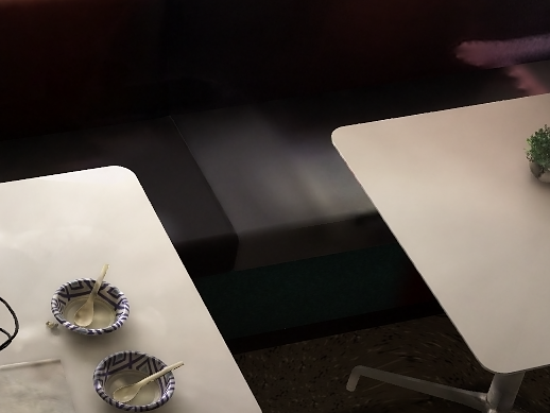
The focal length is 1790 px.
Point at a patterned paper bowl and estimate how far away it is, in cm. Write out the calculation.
Pixel: (80, 290)
Edge pixels: (50, 306), (129, 306)
Span in the image = 129 − 50 = 79 px
True span ≈ 15.0 cm
Distance = focal length × true span ÷ span in the image = 1790 × 15.0 ÷ 79 = 339.9 cm
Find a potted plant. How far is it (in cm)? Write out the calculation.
Pixel: (538, 161)
Edge pixels: (540, 128), (540, 180)
Span in the image = 180 − 128 = 52 px
True span ≈ 11.0 cm
Distance = focal length × true span ÷ span in the image = 1790 × 11.0 ÷ 52 = 378.7 cm
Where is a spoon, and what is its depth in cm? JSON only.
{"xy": [125, 397], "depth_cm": 329.0}
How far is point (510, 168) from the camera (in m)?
3.897
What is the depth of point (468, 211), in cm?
377.7
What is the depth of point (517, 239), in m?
3.730
